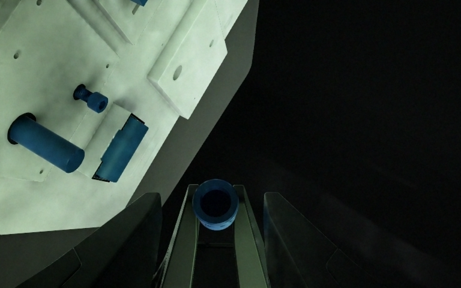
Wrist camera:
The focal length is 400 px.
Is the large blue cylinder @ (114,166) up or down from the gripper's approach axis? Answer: down
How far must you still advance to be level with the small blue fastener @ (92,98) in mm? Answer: 156 mm
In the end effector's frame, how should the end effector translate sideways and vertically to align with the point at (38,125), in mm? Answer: 110 mm to the left / 23 mm down
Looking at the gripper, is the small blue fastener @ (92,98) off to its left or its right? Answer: left
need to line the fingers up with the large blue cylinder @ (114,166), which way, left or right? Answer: left
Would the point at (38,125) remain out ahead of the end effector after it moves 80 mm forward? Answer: yes
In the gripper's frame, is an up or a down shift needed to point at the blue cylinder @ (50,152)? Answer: down
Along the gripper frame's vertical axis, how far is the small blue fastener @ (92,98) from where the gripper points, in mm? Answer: 19 mm down
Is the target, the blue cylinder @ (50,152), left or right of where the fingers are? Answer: left
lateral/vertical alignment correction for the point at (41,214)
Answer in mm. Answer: 152 mm to the left / 127 mm down
